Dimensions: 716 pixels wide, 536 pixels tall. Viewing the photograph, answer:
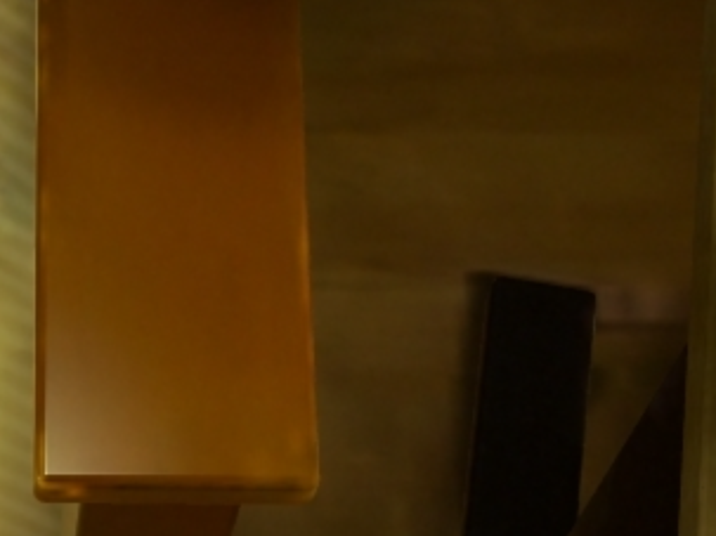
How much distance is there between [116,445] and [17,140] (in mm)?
178

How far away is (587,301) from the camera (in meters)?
1.523

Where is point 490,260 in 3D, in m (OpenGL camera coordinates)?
(0.086, 0.005, -1.619)

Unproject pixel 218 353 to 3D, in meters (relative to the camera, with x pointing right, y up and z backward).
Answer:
(-0.032, -0.020, -0.569)

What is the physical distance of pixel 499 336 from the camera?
1.504m

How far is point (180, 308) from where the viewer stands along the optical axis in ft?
1.880

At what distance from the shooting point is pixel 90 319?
0.568 m

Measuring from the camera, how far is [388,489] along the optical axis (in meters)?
1.537

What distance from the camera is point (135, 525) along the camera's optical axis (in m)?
0.626

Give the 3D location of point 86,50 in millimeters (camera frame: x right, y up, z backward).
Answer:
(-66, 53, -600)

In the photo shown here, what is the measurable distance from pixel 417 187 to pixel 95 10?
3.397 feet

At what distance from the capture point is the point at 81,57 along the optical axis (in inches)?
23.56

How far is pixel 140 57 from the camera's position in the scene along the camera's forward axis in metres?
0.601

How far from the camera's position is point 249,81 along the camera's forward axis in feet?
1.977
